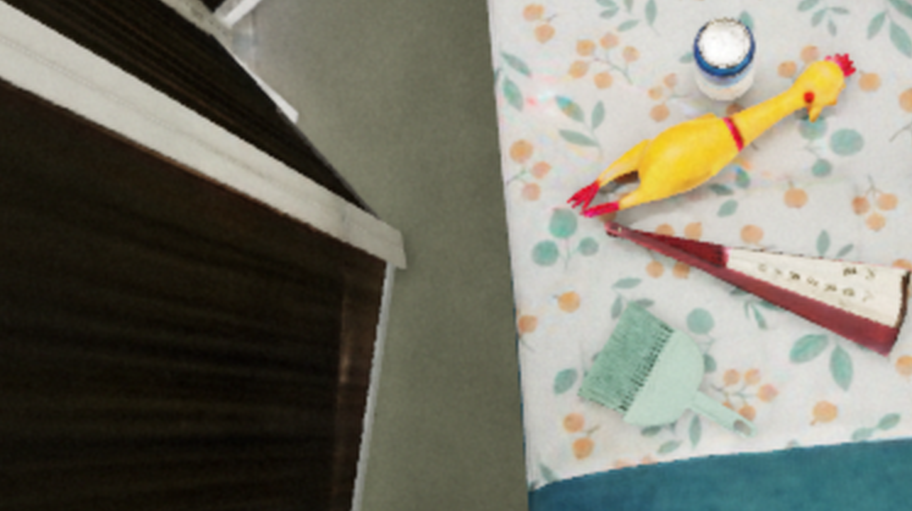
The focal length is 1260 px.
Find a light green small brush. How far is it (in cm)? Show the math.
Position in the image: (680, 372)
Endpoints: (603, 346), (757, 433)
Size in the image = sqrt((757 - 603)^2 + (433 - 346)^2) = 177 px
Actual size ≈ 19.2 cm
Distance = focal length * actual size / size in the image = 1260 * 19.2 / 177 = 136.7 cm
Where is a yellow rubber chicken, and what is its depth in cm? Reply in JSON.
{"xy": [683, 150], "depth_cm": 135.9}
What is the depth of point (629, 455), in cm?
140.6
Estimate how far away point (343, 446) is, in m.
2.030
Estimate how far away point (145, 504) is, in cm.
137.4
